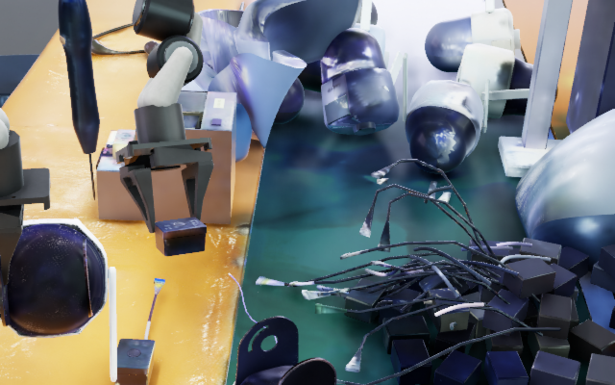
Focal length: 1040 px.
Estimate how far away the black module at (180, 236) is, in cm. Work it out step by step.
Physical size ≈ 5.9 cm
Opposite edges: (155, 240), (205, 233)
Size in the image = √((205 − 155)² + (240 − 233)²) = 50 px
Distance from the camera = focal length × physical size ÷ size in the image = 1040 × 5.9 ÷ 50 = 122.7 cm
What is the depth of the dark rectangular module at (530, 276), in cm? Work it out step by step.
Physical size ≈ 6.6 cm
Opposite edges: (503, 283), (556, 271)
Size in the image = √((556 − 503)² + (283 − 271)²) = 54 px
Distance from the camera = focal length × physical size ÷ size in the image = 1040 × 6.6 ÷ 54 = 127.1 cm
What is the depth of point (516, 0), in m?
2.441
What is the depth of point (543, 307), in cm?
125.5
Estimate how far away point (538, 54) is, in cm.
164.1
